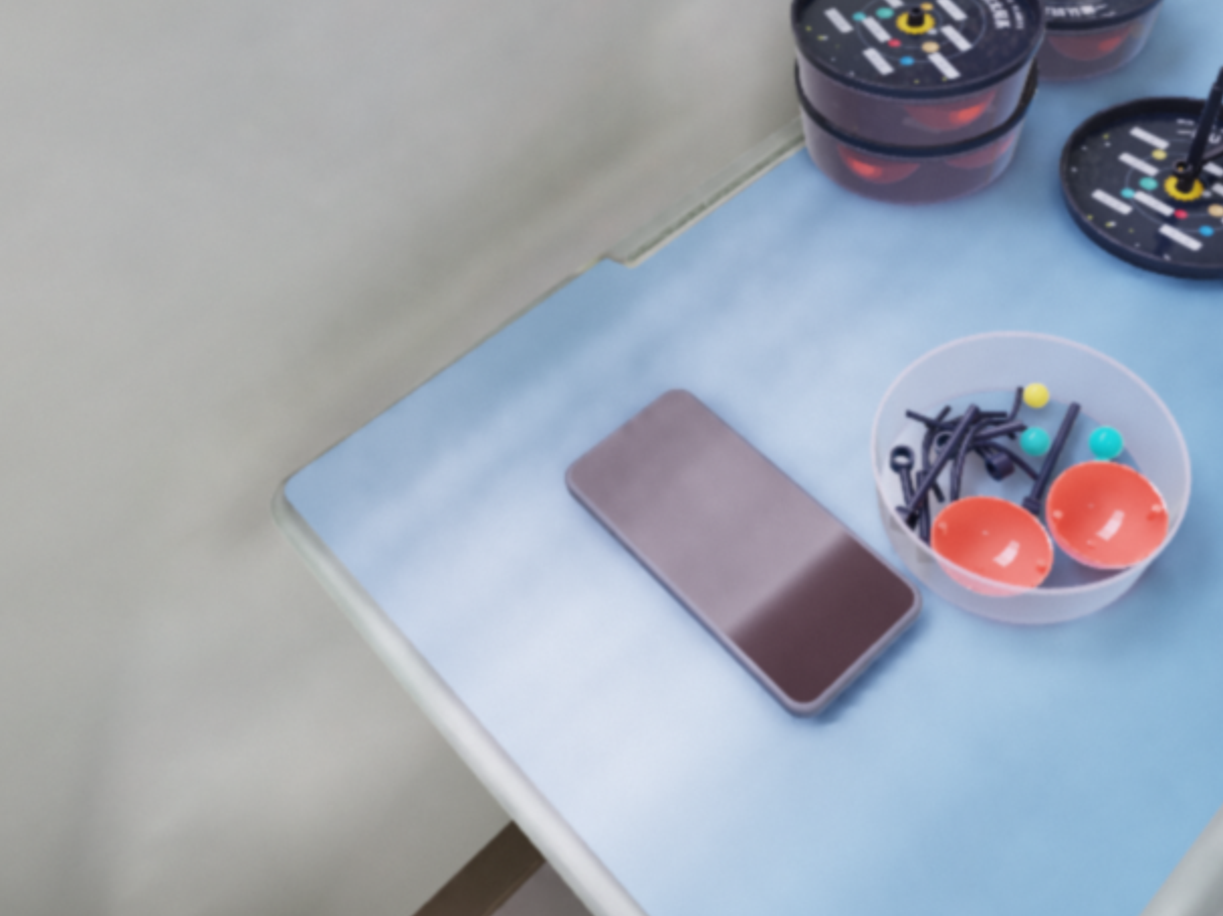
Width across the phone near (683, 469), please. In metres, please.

0.074

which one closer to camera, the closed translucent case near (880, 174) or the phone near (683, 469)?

phone

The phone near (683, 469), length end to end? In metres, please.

0.155

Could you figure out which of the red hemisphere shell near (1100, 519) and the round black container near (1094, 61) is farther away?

round black container

